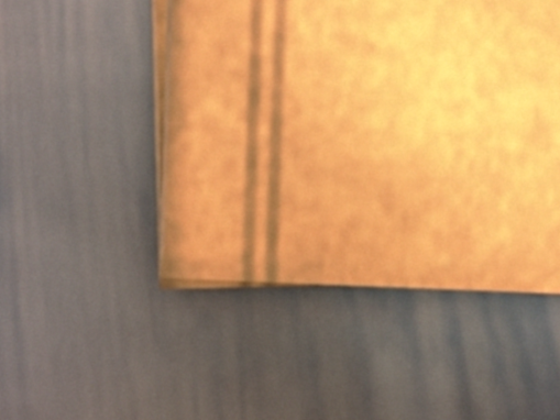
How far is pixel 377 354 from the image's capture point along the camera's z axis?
154mm

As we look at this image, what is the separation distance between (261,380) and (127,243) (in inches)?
1.34

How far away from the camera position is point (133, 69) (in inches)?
6.13

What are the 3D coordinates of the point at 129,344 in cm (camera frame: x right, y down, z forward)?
(-2.6, 2.4, 15.8)

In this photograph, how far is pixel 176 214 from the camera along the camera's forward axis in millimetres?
146

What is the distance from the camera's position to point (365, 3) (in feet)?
0.460

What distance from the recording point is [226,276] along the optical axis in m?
0.148

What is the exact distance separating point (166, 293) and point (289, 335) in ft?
0.076

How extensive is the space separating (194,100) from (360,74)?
0.028 metres

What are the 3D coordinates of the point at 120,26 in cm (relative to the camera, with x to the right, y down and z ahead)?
(-2.8, -3.2, 15.6)

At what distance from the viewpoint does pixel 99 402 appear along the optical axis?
0.159m

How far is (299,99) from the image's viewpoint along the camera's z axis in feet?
0.468

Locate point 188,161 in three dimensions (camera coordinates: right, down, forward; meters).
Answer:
(-0.015, -0.008, 0.145)

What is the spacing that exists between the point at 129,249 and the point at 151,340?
17 millimetres

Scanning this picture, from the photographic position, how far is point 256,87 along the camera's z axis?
0.469ft

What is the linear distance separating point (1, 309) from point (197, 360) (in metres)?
0.036

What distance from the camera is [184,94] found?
0.144 meters
